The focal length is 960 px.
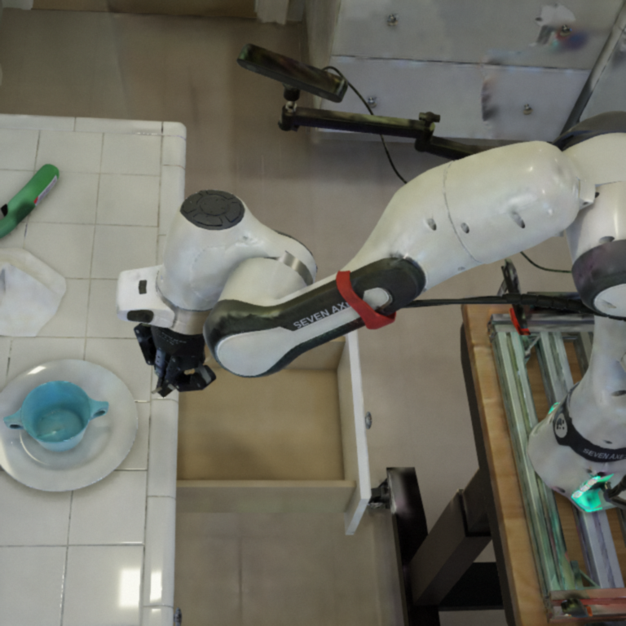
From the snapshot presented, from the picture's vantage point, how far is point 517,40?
2.673 metres

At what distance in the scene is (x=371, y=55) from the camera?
2.688 m

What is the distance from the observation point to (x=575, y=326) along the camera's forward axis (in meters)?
1.651

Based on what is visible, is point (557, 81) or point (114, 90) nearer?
point (557, 81)

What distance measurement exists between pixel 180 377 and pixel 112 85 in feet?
6.631

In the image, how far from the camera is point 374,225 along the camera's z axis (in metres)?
2.902

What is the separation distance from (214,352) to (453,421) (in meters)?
1.627

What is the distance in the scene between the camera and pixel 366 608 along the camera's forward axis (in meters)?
2.276

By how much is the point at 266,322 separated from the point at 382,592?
146.8 cm

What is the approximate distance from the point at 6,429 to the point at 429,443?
1.373 metres

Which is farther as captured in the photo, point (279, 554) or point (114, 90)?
point (114, 90)

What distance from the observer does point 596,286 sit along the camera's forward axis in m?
0.915

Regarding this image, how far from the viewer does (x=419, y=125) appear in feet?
5.122

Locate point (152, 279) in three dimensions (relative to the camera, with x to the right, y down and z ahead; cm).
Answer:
(-19.3, -4.1, 116.2)

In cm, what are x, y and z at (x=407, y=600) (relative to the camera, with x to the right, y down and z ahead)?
(20.6, 62.2, 208.9)

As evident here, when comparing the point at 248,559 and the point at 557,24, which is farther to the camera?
the point at 557,24

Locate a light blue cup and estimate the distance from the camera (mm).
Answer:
[68,404], 1418 mm

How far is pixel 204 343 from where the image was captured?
3.977ft
